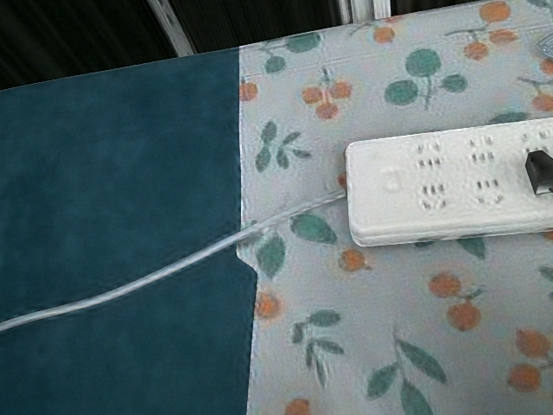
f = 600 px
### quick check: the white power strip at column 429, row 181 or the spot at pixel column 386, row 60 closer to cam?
The white power strip at column 429, row 181

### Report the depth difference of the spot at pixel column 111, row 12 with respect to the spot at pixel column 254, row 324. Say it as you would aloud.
Five hundred eighty-two millimetres

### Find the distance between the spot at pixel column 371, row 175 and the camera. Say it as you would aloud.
Four hundred ninety-four millimetres

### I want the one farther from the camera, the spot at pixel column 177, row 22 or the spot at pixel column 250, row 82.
The spot at pixel column 177, row 22

